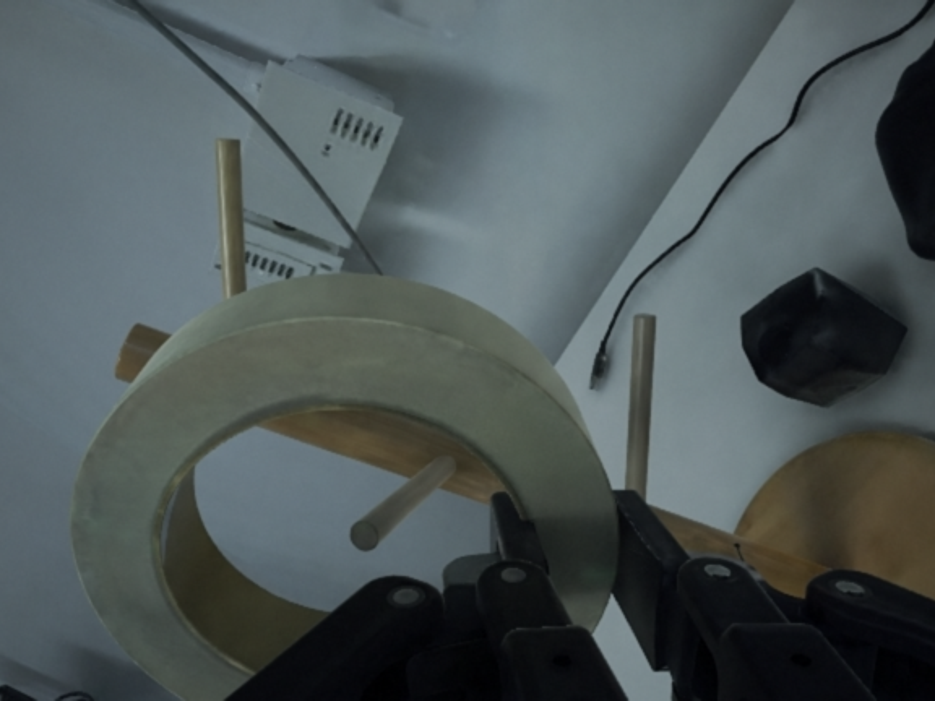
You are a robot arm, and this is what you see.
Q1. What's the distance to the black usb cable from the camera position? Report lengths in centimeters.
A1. 65.6

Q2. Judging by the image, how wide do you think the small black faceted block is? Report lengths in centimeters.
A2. 7.2

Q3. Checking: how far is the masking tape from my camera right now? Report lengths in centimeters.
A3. 14.6

